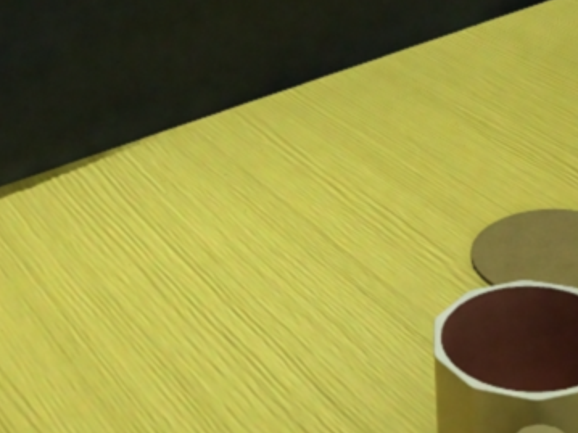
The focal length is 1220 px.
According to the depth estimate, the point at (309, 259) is 77.0 centimeters from the camera.
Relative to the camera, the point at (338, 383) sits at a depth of 66.2 centimeters.
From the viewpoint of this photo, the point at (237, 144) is 91.6 centimeters away.
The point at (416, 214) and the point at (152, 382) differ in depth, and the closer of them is the point at (152, 382).
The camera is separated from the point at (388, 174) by 85.4 centimeters.
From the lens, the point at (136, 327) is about 72.5 centimeters away.
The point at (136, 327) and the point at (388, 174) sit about 22.7 centimeters from each other.
